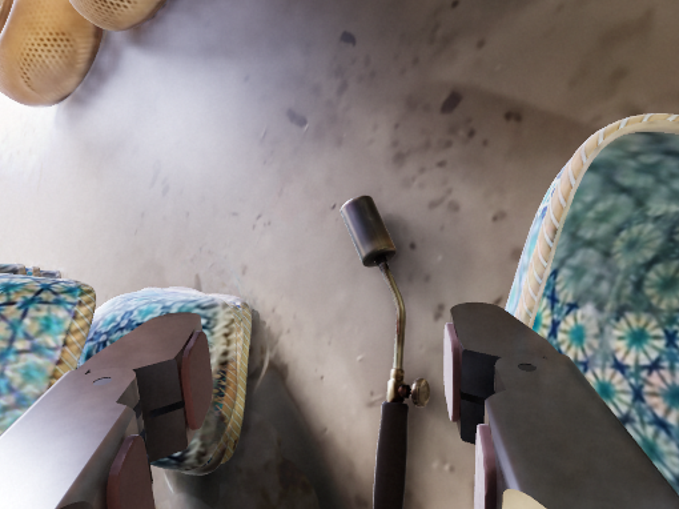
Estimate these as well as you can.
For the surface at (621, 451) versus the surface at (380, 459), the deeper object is the surface at (380, 459).
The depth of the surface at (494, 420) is 11.3 cm.
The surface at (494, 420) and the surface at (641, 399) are 31.2 cm apart.
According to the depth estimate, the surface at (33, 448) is 11.2 cm from the camera.
